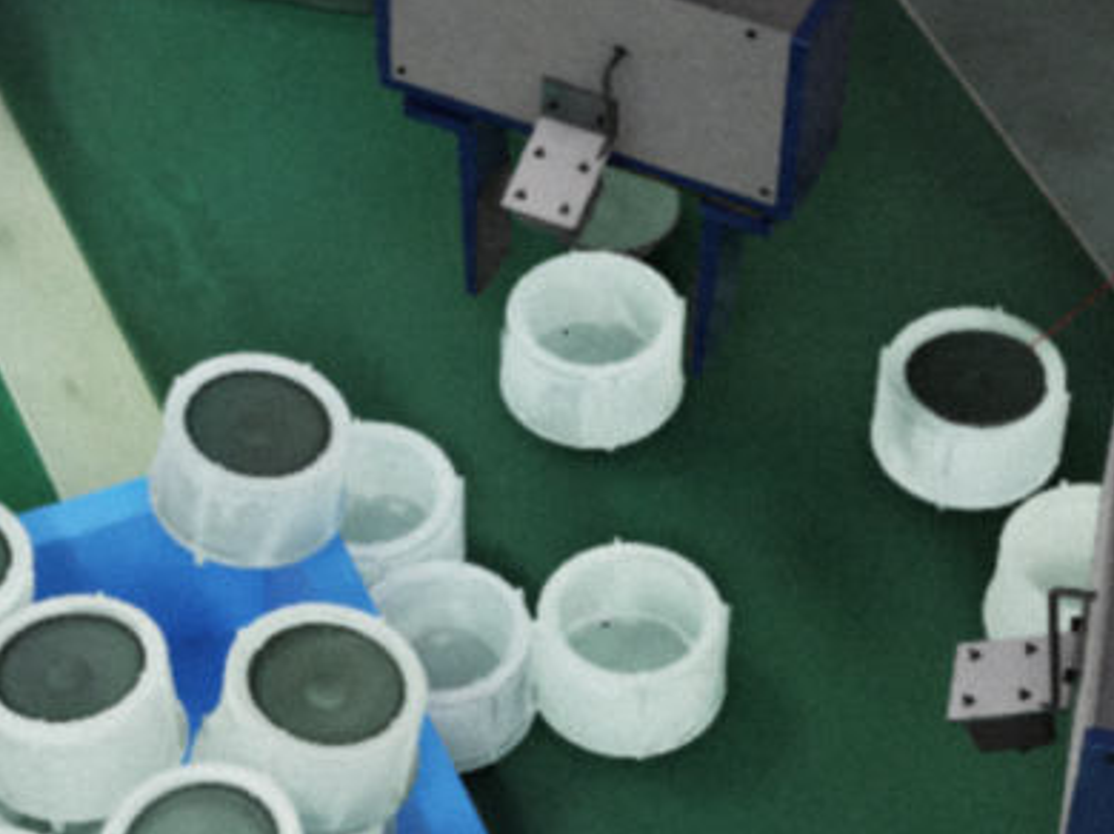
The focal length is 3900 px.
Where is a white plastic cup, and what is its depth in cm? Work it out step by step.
Pixel: (615, 335)
Endpoints: (586, 448), (599, 251)
Apparent size = √((599 - 586)² + (448 - 251)²) = 197 px
Actual size ≈ 7.3 cm
Distance = focal length · actual size / apparent size = 3900 · 7.3 / 197 = 144.5 cm
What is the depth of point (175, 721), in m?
1.22
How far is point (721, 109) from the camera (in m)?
1.27
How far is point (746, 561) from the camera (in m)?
1.39
